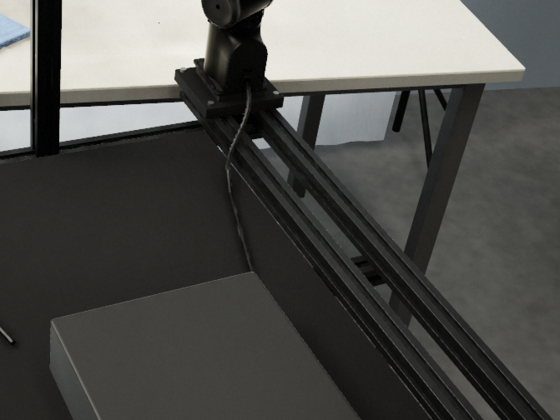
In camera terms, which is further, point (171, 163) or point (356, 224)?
point (171, 163)

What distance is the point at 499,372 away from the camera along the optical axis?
1.109 metres

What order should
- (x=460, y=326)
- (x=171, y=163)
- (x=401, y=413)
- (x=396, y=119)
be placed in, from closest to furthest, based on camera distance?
(x=401, y=413), (x=460, y=326), (x=171, y=163), (x=396, y=119)

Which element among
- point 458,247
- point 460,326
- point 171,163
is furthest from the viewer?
point 458,247

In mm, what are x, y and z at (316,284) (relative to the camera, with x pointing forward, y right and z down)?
(1211, 44, 89)

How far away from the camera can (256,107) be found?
4.749 feet

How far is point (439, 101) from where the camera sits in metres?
2.969

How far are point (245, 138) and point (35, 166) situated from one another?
285 millimetres

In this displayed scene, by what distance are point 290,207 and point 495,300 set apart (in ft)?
4.048

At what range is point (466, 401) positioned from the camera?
41.84 inches

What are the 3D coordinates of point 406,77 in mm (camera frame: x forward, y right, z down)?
(1638, 204, -213)

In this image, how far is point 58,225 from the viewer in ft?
4.021

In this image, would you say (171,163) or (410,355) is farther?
(171,163)

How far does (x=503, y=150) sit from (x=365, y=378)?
1.946 metres

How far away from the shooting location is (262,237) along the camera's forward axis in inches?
49.84

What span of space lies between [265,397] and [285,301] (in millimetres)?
229

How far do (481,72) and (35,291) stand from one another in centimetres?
88.1

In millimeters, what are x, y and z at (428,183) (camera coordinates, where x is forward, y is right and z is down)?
(1897, 277, -49)

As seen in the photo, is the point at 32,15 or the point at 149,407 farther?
the point at 32,15

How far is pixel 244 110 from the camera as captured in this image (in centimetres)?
143.9

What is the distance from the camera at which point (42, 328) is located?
42.77 inches

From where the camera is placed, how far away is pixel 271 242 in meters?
1.262

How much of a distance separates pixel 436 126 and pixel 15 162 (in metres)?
1.862
